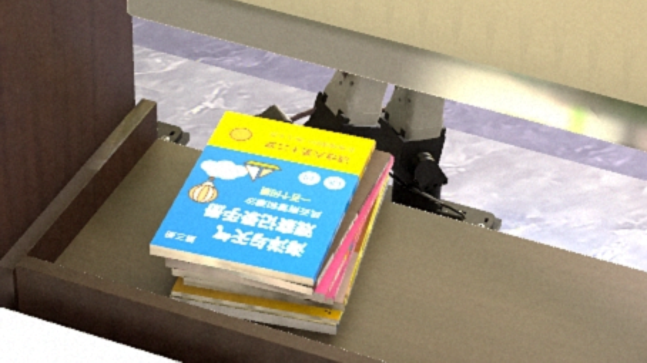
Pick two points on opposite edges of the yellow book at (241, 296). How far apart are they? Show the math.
Physical size: about 16.9 cm
Endpoints: (174, 285), (341, 314)
Size in the image = sqrt((341 - 174)^2 + (314 - 285)^2) = 169 px
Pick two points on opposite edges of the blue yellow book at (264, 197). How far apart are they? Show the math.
Physical size: about 16.7 cm
Endpoints: (185, 182), (344, 213)
Size in the image = sqrt((344 - 185)^2 + (213 - 182)^2) = 162 px
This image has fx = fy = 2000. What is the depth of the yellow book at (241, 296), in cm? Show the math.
Distance = focal length * physical size / size in the image = 2000 * 16.9 / 169 = 200.0 cm
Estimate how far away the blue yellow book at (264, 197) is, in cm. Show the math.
Distance = focal length * physical size / size in the image = 2000 * 16.7 / 162 = 206.2 cm
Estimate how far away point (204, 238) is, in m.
1.954
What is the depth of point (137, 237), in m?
2.051
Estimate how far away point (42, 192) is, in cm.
199.0
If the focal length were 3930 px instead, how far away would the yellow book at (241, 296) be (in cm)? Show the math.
Distance = focal length * physical size / size in the image = 3930 * 16.9 / 169 = 393.0 cm
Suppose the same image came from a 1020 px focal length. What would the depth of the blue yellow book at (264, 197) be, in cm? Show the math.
Distance = focal length * physical size / size in the image = 1020 * 16.7 / 162 = 105.1 cm
